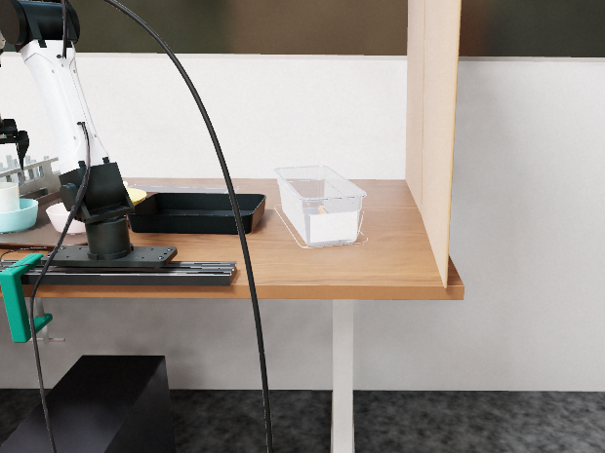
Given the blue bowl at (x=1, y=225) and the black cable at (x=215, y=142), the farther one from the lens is the blue bowl.
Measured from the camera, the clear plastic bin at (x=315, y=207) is 1.00 m away.
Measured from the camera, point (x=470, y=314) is 1.71 m away.
